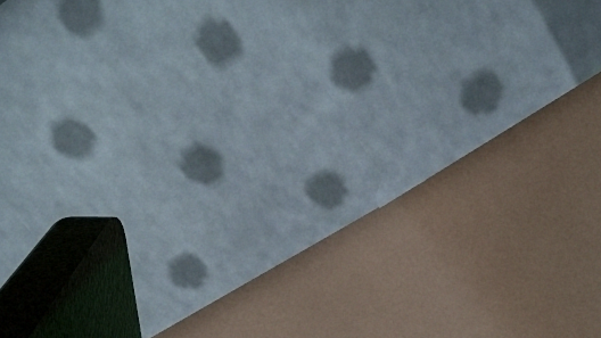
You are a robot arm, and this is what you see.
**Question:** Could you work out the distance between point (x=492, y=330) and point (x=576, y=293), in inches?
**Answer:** 0.9

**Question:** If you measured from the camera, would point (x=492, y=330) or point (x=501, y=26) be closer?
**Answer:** point (x=501, y=26)

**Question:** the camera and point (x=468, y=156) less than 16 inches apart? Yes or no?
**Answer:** yes

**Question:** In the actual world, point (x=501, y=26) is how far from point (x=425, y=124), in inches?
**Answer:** 0.9

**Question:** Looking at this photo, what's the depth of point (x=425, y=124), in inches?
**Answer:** 5.9

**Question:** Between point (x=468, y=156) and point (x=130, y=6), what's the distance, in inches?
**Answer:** 2.9

